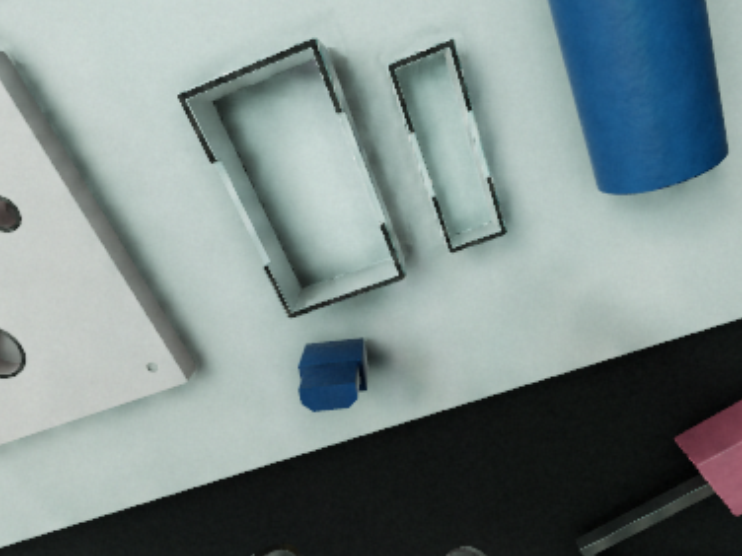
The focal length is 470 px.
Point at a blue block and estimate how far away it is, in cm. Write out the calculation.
Location: (322, 381)
Opposite edges: (300, 379), (366, 371)
Apparent span = sqrt((366 - 300)**2 + (379 - 371)**2) = 66 px
Real span ~ 2.1 cm
Depth = focal length * real span / apparent span = 470 * 2.1 / 66 = 15.0 cm
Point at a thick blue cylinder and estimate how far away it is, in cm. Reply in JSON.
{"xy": [606, 40], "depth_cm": 10.6}
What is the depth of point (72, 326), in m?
0.15
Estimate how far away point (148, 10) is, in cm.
12.6
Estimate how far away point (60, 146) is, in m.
0.14
